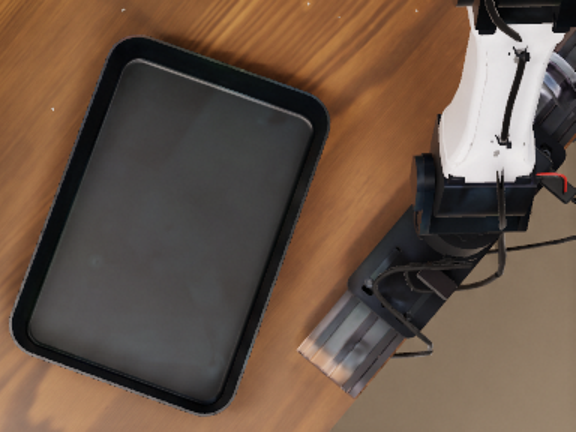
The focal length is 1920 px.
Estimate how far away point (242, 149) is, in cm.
155.7
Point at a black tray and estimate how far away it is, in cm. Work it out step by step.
Pixel: (219, 167)
Opposite edges: (111, 385), (228, 64)
Size in the image = sqrt((228 - 111)^2 + (385 - 64)^2) = 342 px
Actual size: about 27.3 cm
Depth = focal length * actual size / size in the image = 1920 * 27.3 / 342 = 153.3 cm
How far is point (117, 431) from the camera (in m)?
1.531
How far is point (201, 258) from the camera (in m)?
1.546
